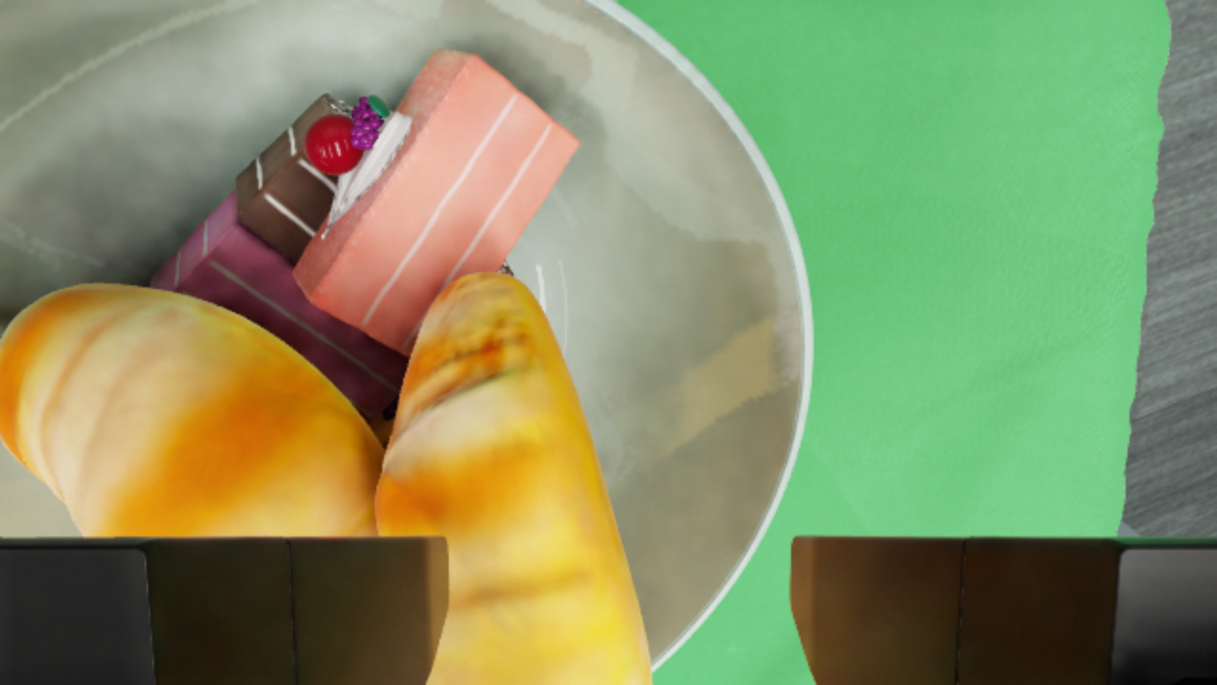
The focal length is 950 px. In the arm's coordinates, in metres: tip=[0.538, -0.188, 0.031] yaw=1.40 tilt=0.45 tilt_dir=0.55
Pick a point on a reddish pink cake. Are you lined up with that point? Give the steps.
Reddish pink cake: pixel (398, 202)
Spot straight below the gripper: (554, 431)
Offset right in the picture ≈ -0.018 m
Offset up in the picture ≈ 0.023 m
Picture right, in the arm's axes = (cos(yaw), sin(yaw)) = (cos(1.40), sin(1.40)) = (0.170, 0.985)
Picture up, in the arm's axes = (-sin(yaw), cos(yaw)) = (-0.985, 0.170)
Move = offset right * picture right + offset up * picture up = -0.018 * (0.170, 0.985) + 0.023 * (-0.985, 0.170) = (-0.026, -0.014) m
Goal = tip + move = (0.538, -0.188) + (-0.026, -0.014) = (0.512, -0.202) m
Length of the move = sqrt((-0.026)^2 + (-0.014)^2) = 0.030 m
Lined up (within 0.02 m)? 0.030 >= 0.02, so no
